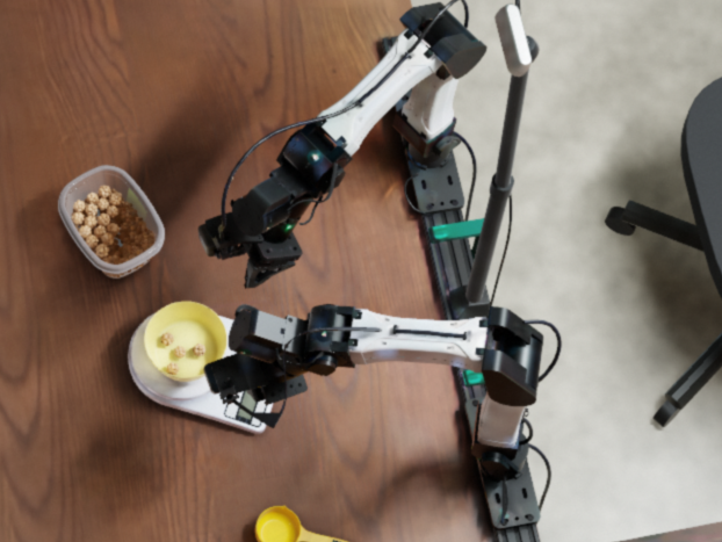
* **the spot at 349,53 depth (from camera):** 4.47 meters
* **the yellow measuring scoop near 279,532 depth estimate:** 4.17 meters
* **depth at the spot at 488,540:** 4.19 meters
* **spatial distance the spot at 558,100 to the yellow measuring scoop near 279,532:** 1.40 meters
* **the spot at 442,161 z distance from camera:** 4.37 meters
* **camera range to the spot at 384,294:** 4.32 meters
